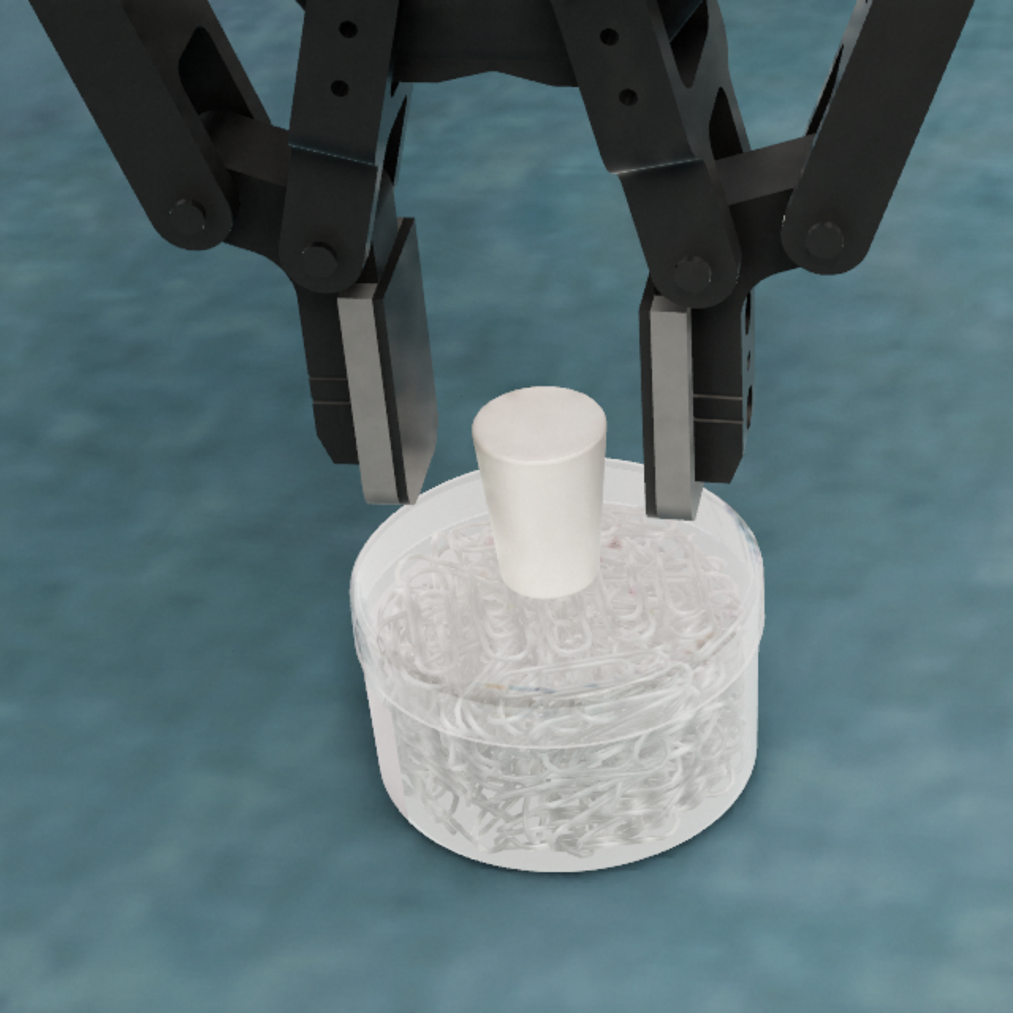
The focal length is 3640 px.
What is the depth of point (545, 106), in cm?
73.7
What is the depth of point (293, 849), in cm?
55.4
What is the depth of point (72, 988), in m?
0.532
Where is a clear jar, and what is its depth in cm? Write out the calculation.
Location: (516, 789)
Edge pixels: (381, 778), (756, 754)
Span in the image = sqrt((756 - 381)^2 + (778 - 754)^2) = 376 px
True span ≈ 5.7 cm
Depth = focal length * true span / span in the image = 3640 * 5.7 / 376 = 55.2 cm
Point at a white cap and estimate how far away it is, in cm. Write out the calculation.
Location: (553, 488)
Edge pixels: (538, 386), (538, 597)
Span in the image = 597 - 386 = 211 px
True span ≈ 3.1 cm
Depth = focal length * true span / span in the image = 3640 * 3.1 / 211 = 53.5 cm
